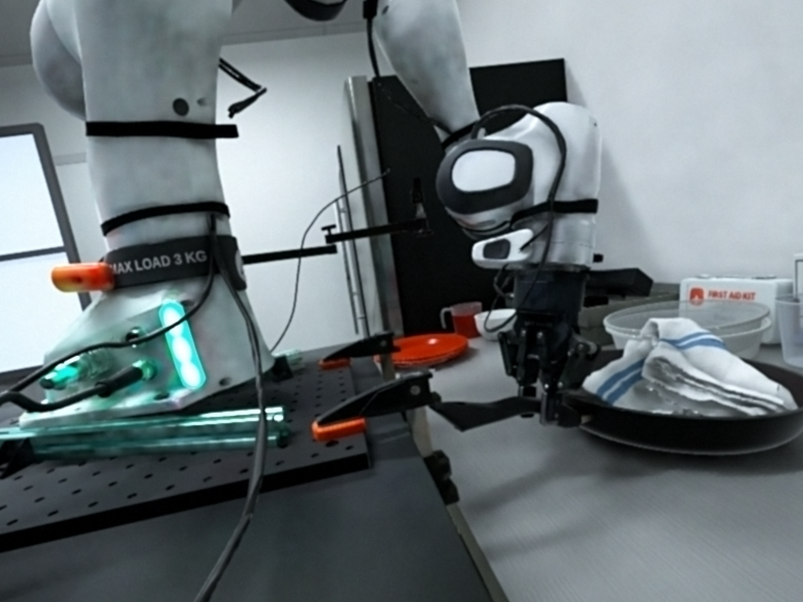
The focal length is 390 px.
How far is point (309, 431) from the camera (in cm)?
32.7
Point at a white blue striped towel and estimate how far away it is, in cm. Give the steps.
Position in the image: (683, 369)
Edge pixels: (692, 412), (729, 352)
Size in pixels = √((729 − 692)² + (412 − 352)²) = 70 px
Physical size ≈ 8.7 cm
Depth = focal length × physical size ÷ size in pixels = 390 × 8.7 ÷ 70 = 48.5 cm
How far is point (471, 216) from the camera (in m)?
0.461
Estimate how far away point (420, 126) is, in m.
1.273
